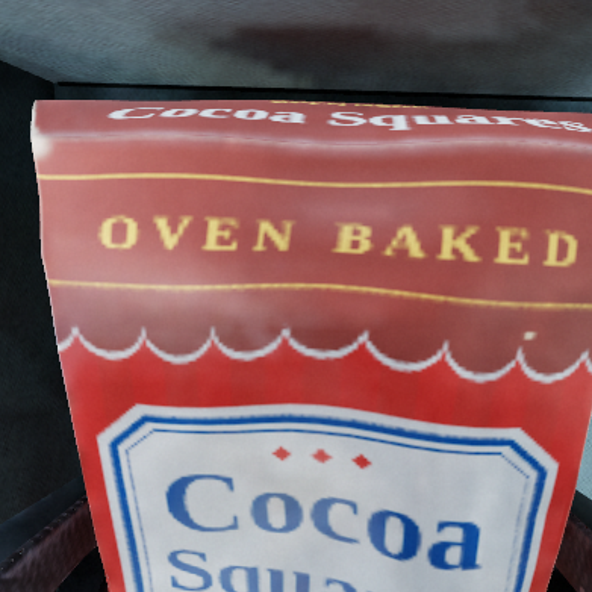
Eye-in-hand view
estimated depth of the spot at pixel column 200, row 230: 4.5 cm
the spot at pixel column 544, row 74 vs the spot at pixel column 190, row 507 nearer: the spot at pixel column 190, row 507
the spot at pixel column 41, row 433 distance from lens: 12.7 cm
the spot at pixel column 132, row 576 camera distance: 6.1 cm
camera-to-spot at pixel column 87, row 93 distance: 12.9 cm
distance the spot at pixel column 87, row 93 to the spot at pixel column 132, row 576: 11.4 cm
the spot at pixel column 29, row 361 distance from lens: 12.1 cm
